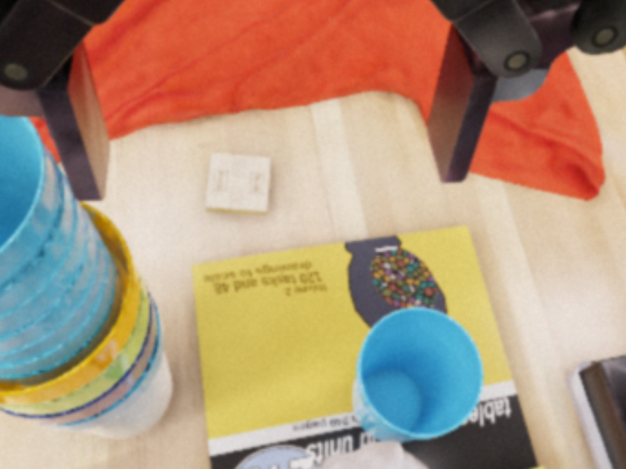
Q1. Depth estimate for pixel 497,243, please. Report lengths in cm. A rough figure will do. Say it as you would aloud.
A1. Fifty-seven centimetres

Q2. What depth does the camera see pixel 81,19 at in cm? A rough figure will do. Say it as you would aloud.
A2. Twelve centimetres

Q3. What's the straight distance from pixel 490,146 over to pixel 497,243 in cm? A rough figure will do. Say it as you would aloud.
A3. Nine centimetres

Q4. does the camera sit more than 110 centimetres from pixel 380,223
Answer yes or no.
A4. No

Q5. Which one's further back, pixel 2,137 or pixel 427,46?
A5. Pixel 427,46

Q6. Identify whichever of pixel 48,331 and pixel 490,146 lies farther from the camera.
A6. Pixel 490,146

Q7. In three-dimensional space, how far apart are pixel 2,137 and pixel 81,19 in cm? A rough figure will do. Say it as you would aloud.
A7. Fifteen centimetres

